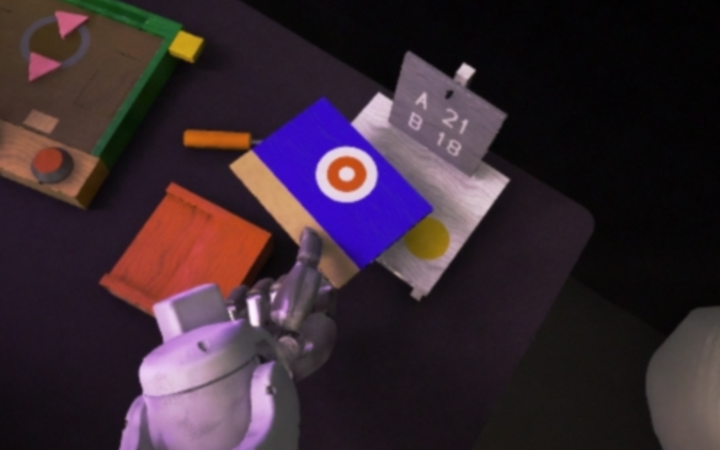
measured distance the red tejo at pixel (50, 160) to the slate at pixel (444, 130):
0.432 meters.
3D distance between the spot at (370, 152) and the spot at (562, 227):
0.273 meters.
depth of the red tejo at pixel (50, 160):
0.651 meters.
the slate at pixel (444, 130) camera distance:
0.631 meters.
